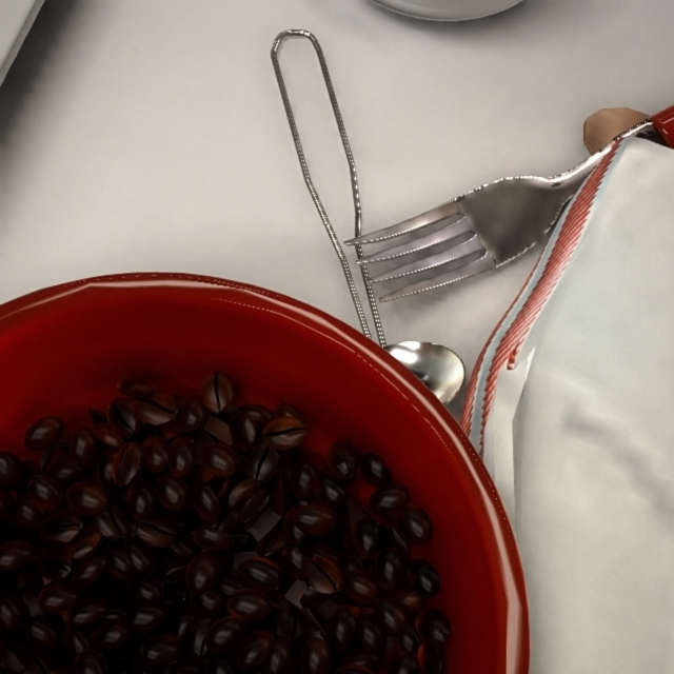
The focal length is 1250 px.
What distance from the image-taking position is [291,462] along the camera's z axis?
32.0 cm

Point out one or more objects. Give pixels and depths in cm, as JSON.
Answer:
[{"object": "metal utensil", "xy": [317, 45], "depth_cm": 37.6}, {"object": "red handled fork", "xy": [522, 211], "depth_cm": 36.2}]

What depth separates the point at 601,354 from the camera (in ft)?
1.058

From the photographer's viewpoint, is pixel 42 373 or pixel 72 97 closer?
pixel 42 373

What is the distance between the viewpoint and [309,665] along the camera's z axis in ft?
0.980

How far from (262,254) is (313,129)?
4.3cm

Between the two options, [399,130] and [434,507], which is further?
[399,130]

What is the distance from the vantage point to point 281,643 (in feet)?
0.987

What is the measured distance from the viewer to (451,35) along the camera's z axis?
385mm

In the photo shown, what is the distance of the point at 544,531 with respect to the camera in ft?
1.008

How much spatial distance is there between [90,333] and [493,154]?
141 mm

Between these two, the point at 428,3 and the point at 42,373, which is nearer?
the point at 42,373

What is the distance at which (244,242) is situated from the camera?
0.358 metres

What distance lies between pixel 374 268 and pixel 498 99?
0.222ft

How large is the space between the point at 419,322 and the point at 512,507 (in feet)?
0.245

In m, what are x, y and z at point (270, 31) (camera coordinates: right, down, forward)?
(-0.020, -0.093, 0.379)

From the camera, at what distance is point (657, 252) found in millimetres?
333

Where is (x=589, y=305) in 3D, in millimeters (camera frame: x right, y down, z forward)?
(65, -8, 323)
